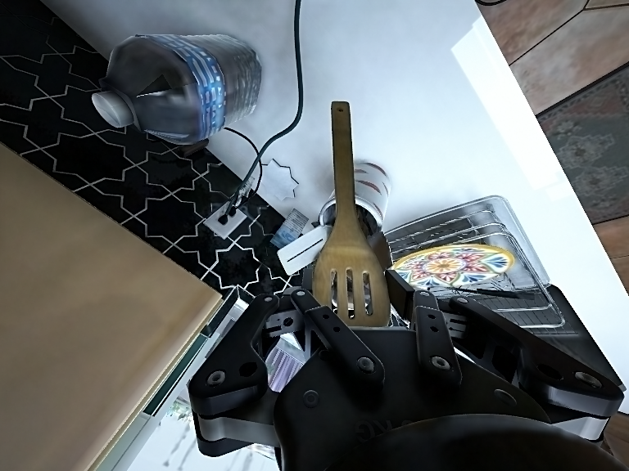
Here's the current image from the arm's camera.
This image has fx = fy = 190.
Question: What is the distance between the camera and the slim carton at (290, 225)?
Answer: That's 651 mm.

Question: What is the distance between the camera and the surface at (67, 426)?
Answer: That's 146 mm.

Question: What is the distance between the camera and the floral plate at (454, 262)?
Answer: That's 491 mm.

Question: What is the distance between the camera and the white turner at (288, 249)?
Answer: That's 460 mm.

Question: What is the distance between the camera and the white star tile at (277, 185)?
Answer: That's 645 mm.

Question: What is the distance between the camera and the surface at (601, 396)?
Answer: That's 60 mm.

